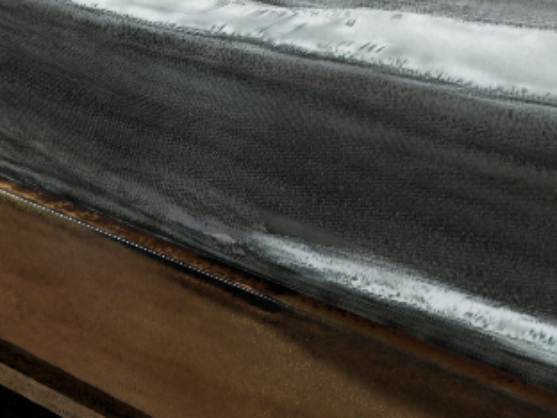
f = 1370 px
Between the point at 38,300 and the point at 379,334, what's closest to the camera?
the point at 379,334
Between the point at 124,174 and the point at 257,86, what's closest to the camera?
the point at 257,86
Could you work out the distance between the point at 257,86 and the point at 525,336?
approx. 17.6 centimeters
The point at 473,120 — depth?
approx. 58.8 centimeters
